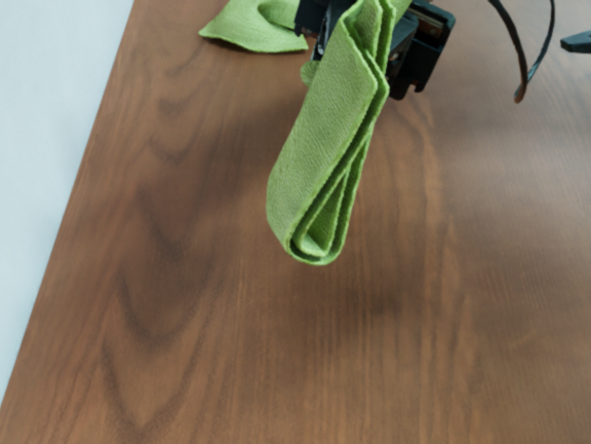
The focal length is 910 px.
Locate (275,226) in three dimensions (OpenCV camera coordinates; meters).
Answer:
(-0.012, 0.003, 0.545)

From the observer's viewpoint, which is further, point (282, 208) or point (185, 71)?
point (185, 71)

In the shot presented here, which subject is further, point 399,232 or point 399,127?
point 399,127

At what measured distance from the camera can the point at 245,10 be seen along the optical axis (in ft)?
3.461

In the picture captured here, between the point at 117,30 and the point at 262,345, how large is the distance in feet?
1.725

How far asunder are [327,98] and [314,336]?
0.829 ft

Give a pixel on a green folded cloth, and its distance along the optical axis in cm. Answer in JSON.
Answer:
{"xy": [360, 47], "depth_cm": 49.6}

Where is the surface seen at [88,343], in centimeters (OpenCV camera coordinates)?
(-15.9, 9.3, 70.6)

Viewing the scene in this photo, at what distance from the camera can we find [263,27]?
3.464 ft

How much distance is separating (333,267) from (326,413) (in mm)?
155

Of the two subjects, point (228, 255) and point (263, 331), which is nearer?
point (263, 331)

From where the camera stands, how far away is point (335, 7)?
0.584 metres

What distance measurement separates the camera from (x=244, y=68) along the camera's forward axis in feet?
3.380

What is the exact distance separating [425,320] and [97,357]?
0.254 m

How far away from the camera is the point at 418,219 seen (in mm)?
816

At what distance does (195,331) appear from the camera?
28.10 inches

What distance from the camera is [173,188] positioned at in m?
0.858

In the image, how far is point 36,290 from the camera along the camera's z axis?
2.474 ft
